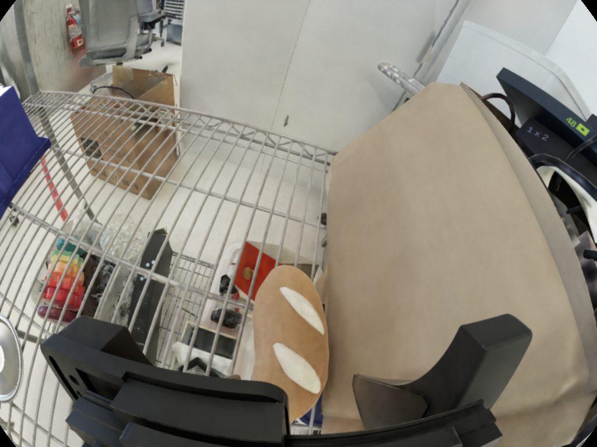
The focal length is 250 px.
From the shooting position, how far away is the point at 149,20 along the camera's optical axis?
1.011 metres

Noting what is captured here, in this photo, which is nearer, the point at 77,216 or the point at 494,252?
the point at 494,252

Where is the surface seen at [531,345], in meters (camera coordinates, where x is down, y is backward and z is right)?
(0.069, -0.083, 0.131)

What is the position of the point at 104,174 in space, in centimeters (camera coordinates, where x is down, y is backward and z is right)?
(-24.3, -95.0, -95.8)

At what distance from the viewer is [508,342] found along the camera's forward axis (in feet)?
0.121

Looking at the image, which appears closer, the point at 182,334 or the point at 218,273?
the point at 182,334

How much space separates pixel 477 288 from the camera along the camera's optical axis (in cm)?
13.2

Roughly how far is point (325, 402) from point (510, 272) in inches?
7.27

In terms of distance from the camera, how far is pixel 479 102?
0.186 metres

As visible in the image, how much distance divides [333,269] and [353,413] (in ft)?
0.480

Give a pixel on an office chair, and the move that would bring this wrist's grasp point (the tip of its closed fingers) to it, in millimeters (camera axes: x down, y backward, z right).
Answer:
(108, 25), offset (-1282, -691, -1136)

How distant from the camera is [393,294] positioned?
187 mm

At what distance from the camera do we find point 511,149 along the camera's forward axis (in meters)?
0.143

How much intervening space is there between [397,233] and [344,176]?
0.425ft

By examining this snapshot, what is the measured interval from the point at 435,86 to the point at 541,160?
0.167 meters

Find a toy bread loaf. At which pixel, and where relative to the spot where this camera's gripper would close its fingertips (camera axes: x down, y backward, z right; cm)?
[285,336], offset (-1.8, -3.3, -0.9)

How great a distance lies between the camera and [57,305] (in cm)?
42.4

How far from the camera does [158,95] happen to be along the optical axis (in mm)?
798

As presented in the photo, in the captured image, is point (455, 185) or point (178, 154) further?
point (178, 154)
